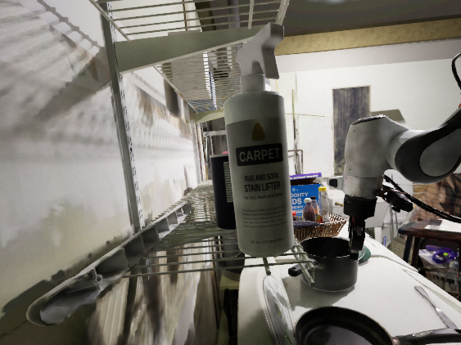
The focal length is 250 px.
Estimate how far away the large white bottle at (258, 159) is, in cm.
30.1
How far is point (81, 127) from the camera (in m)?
0.382
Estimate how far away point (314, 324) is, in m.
0.616
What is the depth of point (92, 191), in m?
0.397
